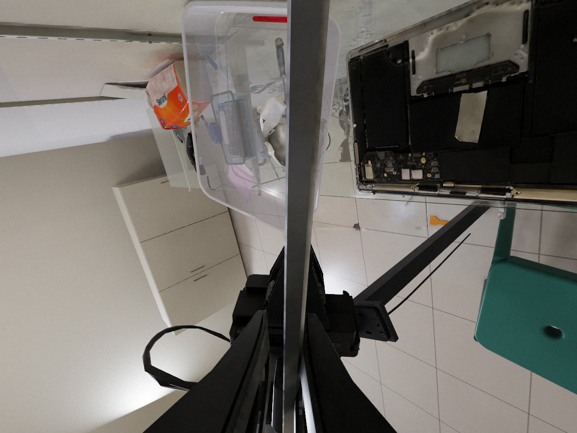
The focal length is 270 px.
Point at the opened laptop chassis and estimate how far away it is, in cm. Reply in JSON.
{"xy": [456, 170], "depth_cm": 33.3}
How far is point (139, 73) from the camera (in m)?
0.768
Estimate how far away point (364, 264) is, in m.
1.711
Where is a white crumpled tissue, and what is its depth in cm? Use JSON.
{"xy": [270, 115], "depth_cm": 49.7}
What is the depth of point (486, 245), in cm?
114.7
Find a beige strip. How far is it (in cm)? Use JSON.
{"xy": [466, 114], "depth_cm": 30.9}
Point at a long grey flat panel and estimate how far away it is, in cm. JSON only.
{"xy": [300, 35], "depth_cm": 3.0}
